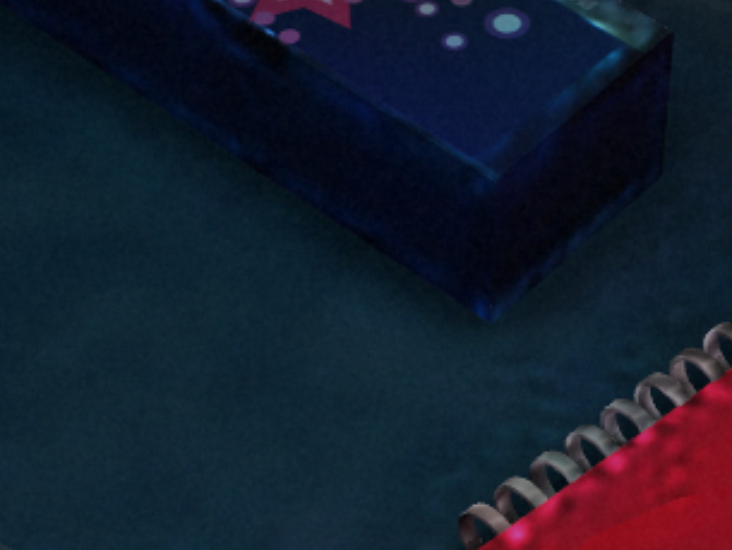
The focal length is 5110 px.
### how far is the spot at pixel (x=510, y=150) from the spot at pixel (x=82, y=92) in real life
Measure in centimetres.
11.1 centimeters

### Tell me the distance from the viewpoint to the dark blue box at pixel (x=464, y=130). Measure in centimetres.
95.1 centimeters

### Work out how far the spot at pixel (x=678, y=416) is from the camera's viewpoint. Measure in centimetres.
93.0 centimeters

